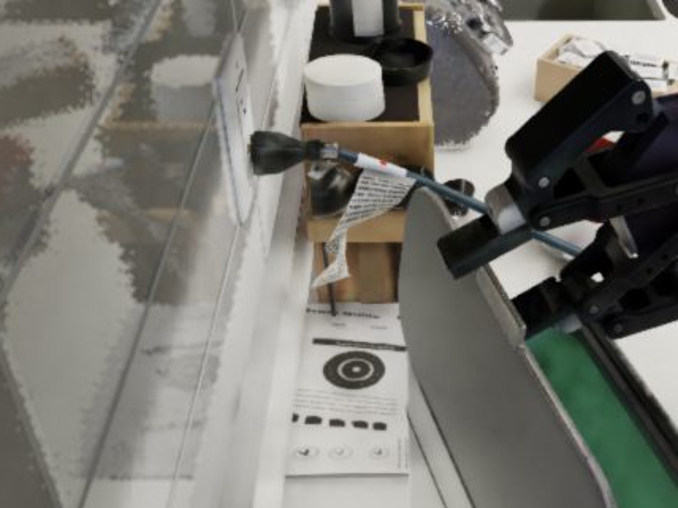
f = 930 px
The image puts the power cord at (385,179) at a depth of 67 cm.
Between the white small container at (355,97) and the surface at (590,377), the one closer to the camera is the surface at (590,377).
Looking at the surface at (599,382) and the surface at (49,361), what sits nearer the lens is the surface at (49,361).
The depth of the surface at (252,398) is 67 cm.
